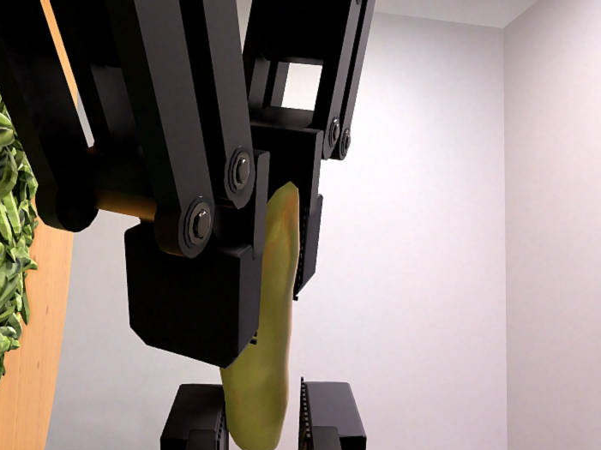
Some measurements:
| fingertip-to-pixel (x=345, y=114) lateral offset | Right by 15 mm |
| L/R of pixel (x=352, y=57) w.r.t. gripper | Right |
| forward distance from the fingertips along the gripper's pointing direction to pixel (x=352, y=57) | 15 mm |
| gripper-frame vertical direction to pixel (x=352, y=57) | Up |
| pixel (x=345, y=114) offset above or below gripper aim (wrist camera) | Up by 55 mm |
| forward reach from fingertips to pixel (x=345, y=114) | 13 mm |
